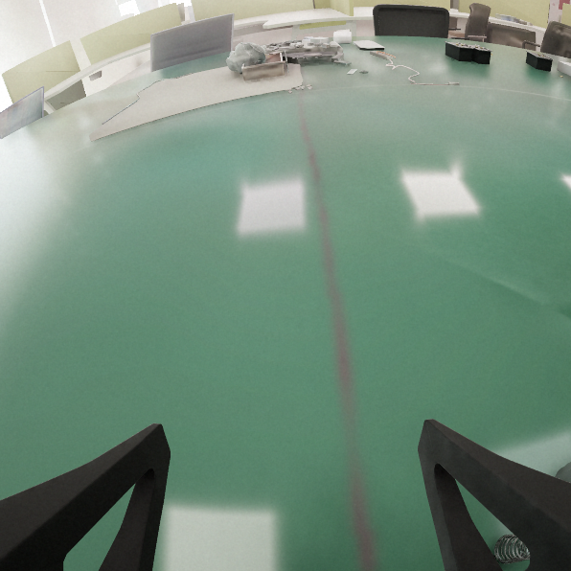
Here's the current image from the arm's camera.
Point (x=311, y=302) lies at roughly 27.5 centimeters from the camera.
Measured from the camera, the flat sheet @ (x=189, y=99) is 74.8 centimeters away.
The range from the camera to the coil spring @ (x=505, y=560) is 12.1 centimeters.
